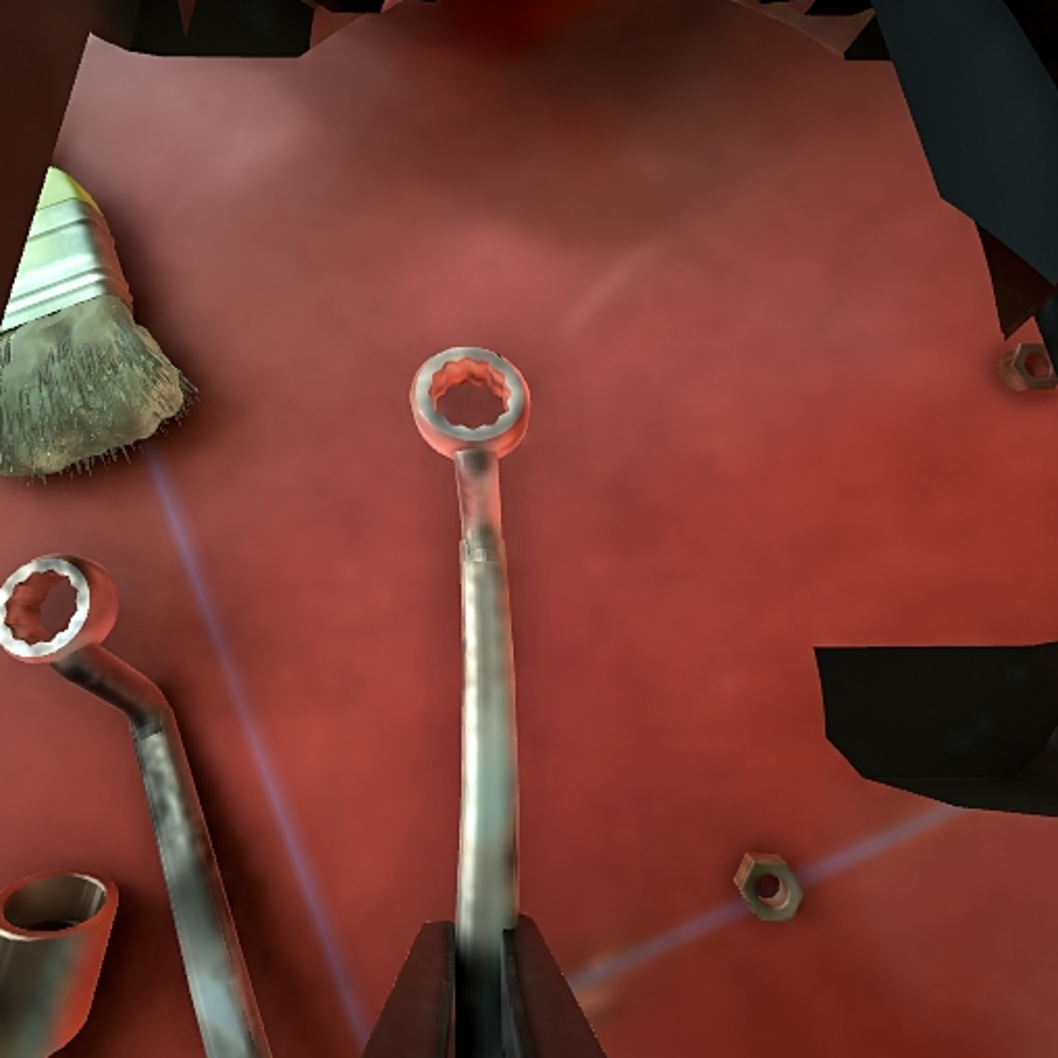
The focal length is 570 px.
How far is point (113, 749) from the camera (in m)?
0.122
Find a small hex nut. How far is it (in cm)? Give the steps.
Position in the image: (786, 905)
Opposite edges: (746, 901), (791, 874)
Span in pixels = sqrt((791 - 746)^2 + (901 - 874)^2) = 52 px
Physical span ≈ 1.0 cm
Distance = focal length * physical span / span in pixels = 570 * 1.0 / 52 = 11.0 cm
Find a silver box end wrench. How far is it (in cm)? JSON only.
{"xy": [483, 622], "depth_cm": 9.3}
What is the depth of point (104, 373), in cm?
11.8
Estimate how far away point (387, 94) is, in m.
0.141
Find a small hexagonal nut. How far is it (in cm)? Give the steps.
Position in the image: (1027, 385)
Opposite edges: (1015, 345), (1034, 394)
Span in pixels = sqrt((1034 - 1015)^2 + (394 - 345)^2) = 53 px
Physical span ≈ 1.1 cm
Distance = focal length * physical span / span in pixels = 570 * 1.1 / 53 = 11.8 cm
